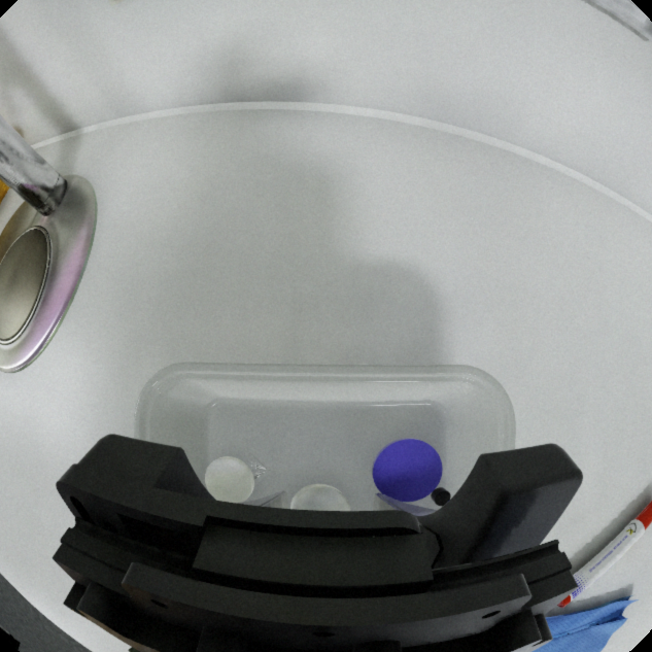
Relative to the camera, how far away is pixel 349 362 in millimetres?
176

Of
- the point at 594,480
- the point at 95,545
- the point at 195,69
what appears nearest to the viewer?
the point at 95,545

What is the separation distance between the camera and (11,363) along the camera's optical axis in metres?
0.178

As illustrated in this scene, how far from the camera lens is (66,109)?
206 millimetres

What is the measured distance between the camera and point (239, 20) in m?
0.139

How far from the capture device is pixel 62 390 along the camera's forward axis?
17.6cm

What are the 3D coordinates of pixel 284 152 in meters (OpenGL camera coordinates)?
(-0.032, 0.135, -0.213)

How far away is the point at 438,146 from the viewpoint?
211 mm

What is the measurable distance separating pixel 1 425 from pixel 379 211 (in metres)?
0.398

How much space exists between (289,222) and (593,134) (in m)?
0.273

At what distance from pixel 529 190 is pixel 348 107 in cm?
17.0

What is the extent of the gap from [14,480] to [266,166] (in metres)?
0.372

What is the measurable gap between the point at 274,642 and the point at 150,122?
14.74 inches

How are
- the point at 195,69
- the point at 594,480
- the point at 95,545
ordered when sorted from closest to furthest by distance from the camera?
the point at 95,545 < the point at 594,480 < the point at 195,69

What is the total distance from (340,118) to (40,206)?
0.306 metres

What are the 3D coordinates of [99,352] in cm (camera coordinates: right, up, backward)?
(-16.5, -2.0, -18.2)

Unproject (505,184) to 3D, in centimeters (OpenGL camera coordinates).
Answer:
(14.5, 11.4, -20.2)

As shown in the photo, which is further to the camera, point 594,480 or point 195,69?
point 195,69

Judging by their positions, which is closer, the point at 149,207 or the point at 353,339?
the point at 353,339

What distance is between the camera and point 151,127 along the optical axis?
0.765ft

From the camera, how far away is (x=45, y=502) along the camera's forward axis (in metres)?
0.155

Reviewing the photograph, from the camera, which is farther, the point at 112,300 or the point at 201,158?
the point at 201,158

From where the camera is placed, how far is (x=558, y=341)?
173 millimetres
